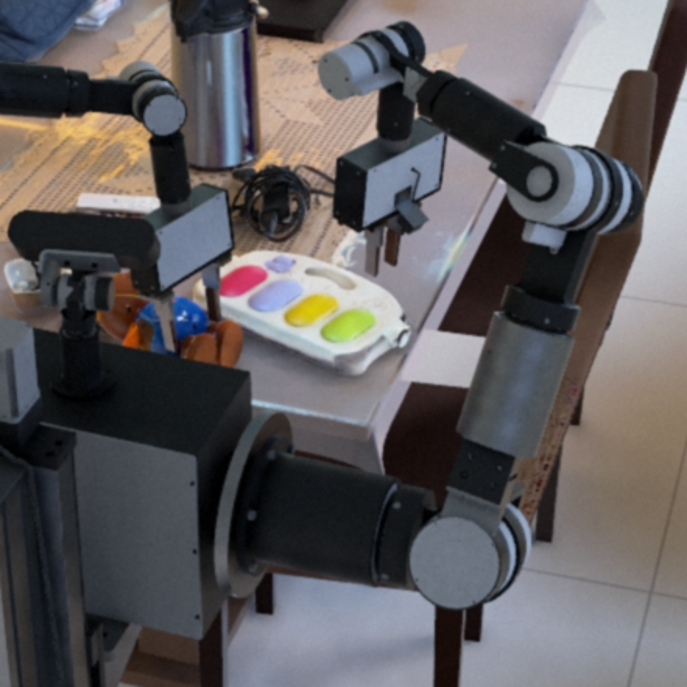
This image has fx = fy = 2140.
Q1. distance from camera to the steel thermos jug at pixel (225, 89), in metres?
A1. Approximately 3.05 meters.

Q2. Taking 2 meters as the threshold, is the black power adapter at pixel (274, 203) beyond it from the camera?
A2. Yes.

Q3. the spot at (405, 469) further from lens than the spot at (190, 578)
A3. Yes.

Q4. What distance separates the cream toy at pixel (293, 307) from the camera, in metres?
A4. Approximately 2.76 meters.

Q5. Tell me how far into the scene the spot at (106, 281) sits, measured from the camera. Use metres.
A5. Approximately 2.23 meters.

